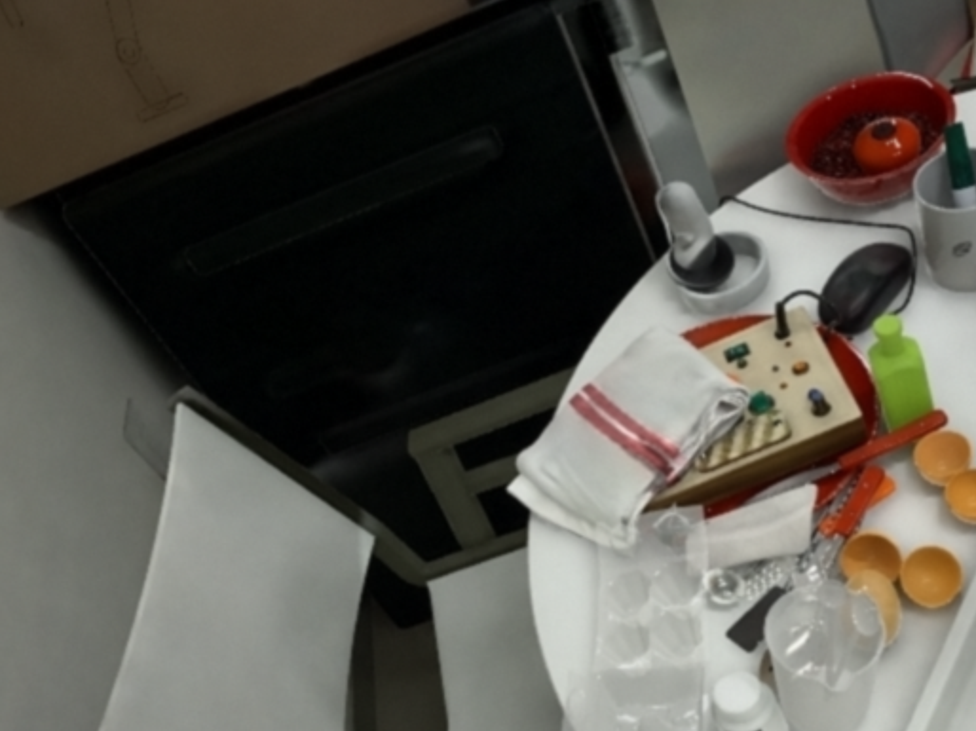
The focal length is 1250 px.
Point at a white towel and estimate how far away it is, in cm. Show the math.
Location: (619, 430)
Opposite edges: (546, 521), (704, 357)
Size in the image = sqrt((704 - 546)**2 + (521 - 357)**2) = 228 px
Physical size ~ 20.1 cm
Distance from the camera = focal length * physical size / size in the image = 1250 * 20.1 / 228 = 110.2 cm
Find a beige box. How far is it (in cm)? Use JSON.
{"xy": [825, 414], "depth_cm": 101.4}
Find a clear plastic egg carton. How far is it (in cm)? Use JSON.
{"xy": [604, 714], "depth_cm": 93.4}
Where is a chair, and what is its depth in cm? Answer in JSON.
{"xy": [274, 650], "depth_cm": 132.3}
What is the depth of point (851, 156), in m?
1.245
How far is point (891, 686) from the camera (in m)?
0.906
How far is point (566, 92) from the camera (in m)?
1.396
